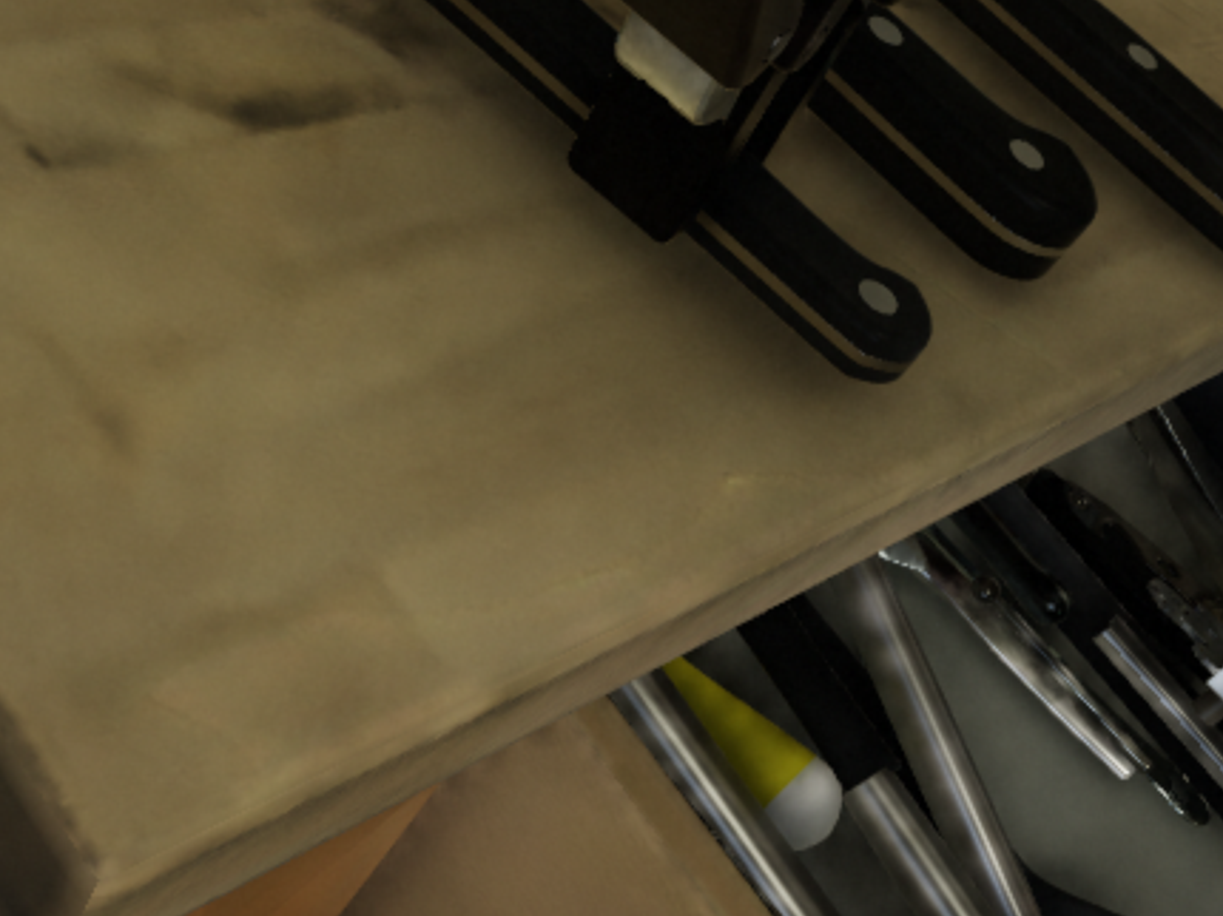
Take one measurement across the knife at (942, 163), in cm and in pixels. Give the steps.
Real size ≈ 2.3 cm
Edges: (912, 204), (990, 99)
Size in pixels = √((990 - 912)² + (204 - 99)²) = 131 px
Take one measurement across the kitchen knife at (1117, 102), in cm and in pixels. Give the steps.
Real size ≈ 2.3 cm
Edges: (1089, 139), (1159, 51)
Size in pixels = √((1159 - 1089)² + (139 - 51)²) = 112 px
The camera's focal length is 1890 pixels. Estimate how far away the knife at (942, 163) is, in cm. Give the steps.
Depth = focal length × real size / size in pixels = 1890 × 2.3 / 131 = 33.2 cm
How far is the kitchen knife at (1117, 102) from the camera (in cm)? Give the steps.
Depth = focal length × real size / size in pixels = 1890 × 2.3 / 112 = 38.8 cm
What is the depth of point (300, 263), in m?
0.26
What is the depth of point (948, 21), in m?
0.39
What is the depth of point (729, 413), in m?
0.29
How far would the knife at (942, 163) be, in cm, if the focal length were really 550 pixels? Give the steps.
Depth = focal length × real size / size in pixels = 550 × 2.3 / 131 = 9.7 cm
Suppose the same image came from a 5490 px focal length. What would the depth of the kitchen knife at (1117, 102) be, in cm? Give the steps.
Depth = focal length × real size / size in pixels = 5490 × 2.3 / 112 = 112.7 cm
